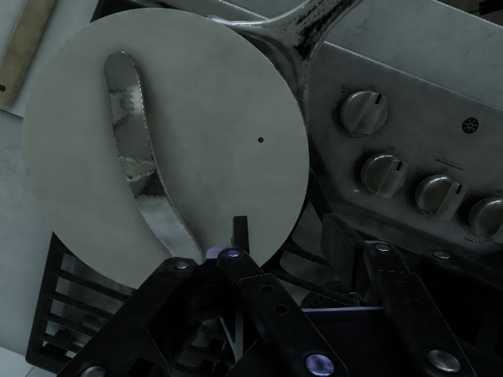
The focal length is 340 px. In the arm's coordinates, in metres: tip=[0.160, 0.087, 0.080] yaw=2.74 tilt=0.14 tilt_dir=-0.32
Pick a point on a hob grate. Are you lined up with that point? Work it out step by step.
Hob grate: pixel (56, 361)
Where the gripper would land: (278, 192)
Error right in the image ≈ -0.281 m
Error up in the image ≈ -0.290 m
Image right, in the arm's axes = (cos(yaw), sin(yaw)) = (cos(2.74), sin(2.74)) = (-0.920, 0.391)
Image up, in the arm's axes = (-sin(yaw), cos(yaw)) = (-0.391, -0.920)
Move = error right · image right + error up · image up = -0.281 · (-0.920, 0.391) + (-0.290) · (-0.391, -0.920) = (0.372, 0.157) m
Goal = tip + move = (0.160, 0.087) + (0.372, 0.157) = (0.532, 0.244) m
Distance to move = √(0.372² + 0.157²) = 0.404 m
Lined up (within 0.02 m)? 0.404 ≥ 0.02, so no
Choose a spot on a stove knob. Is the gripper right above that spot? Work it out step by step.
Stove knob: pixel (370, 116)
Where the gripper would land: (278, 192)
Error right in the image ≈ 0.089 m
Error up in the image ≈ 0.037 m
Image right, in the arm's axes = (cos(yaw), sin(yaw)) = (cos(2.74), sin(2.74)) = (-0.920, 0.391)
Image up, in the arm's axes = (-sin(yaw), cos(yaw)) = (-0.391, -0.920)
Move = error right · image right + error up · image up = 0.089 · (-0.920, 0.391) + 0.037 · (-0.391, -0.920) = (-0.096, 0.001) m
Goal = tip + move = (0.160, 0.087) + (-0.096, 0.001) = (0.064, 0.088) m
Distance to move = √((-0.096)² + 0.001²) = 0.096 m
Lined up (within 0.02 m)? 0.096 ≥ 0.02, so no
